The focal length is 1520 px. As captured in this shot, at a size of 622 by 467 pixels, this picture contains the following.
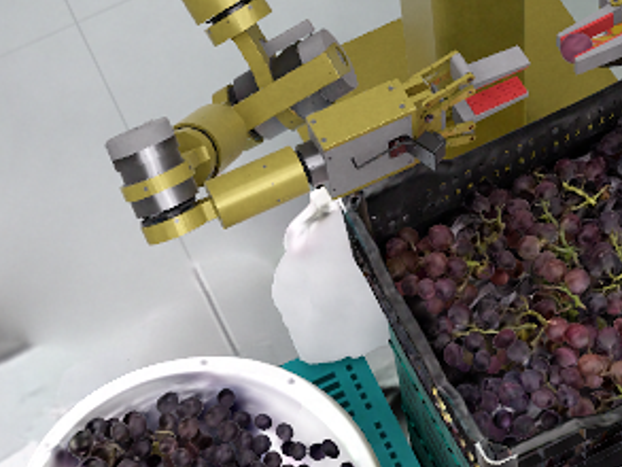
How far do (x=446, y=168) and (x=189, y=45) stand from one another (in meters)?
1.264

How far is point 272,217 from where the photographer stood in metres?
2.746

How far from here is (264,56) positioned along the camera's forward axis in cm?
162.1

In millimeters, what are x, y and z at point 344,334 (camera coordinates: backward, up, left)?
(-2067, -137, -46)

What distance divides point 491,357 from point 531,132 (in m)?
0.278

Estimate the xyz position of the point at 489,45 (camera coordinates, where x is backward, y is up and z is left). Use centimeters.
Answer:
(-216.5, 26.9, -25.5)

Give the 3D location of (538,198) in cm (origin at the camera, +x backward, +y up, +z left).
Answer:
(-179.7, 4.2, -26.9)

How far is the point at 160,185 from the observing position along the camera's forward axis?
4.435 feet

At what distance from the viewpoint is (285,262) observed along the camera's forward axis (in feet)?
6.203

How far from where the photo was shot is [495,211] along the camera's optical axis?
184.4 centimetres

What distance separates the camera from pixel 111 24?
3.008 metres

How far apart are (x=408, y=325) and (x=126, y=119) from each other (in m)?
1.310

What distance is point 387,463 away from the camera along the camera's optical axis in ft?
6.710

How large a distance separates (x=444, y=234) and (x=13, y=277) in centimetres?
120.4

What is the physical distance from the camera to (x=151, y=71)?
294.0 cm

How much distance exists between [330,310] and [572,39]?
66.8cm

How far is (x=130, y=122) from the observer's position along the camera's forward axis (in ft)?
9.472

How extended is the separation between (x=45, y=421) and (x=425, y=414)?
31.55 inches
